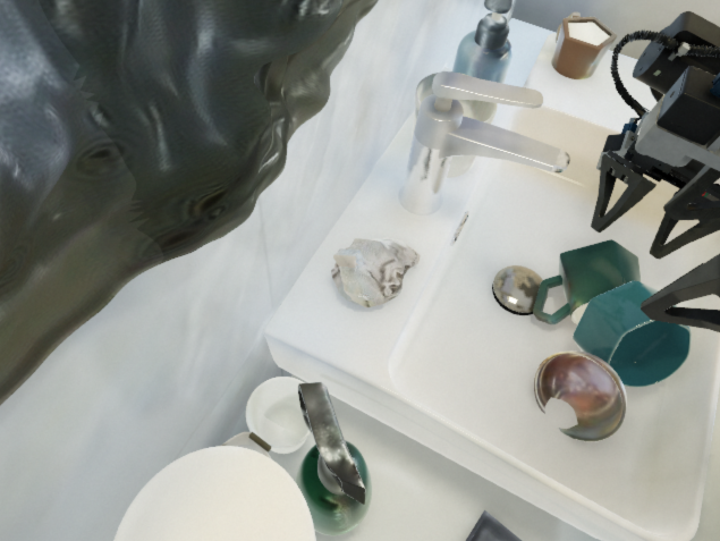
Query: How far is the dark green mug at 585,264 from where the picture was taken, in inches? Roughly is fine. Don't use digits.
Result: twenty-six inches
Query: What distance separates the brown bowl at 591,390 from the camera, in inches? Roughly is fine. Don't use digits.
Result: twenty-four inches
Query: Let me know the depth of the spot at pixel 534,95. Report lengths in inches. Roughly is fine. Don't use digits.
Result: twenty-one inches
Query: What is the depth value of the spot at pixel 417,318, in inches? Roughly is fine. Don't use digits.
Result: twenty-five inches
Query: Checking: how far is the dark green mug at 585,264 from the spot at pixel 407,223, in inches? Roughly is fine. Don't use digits.
Result: eight inches
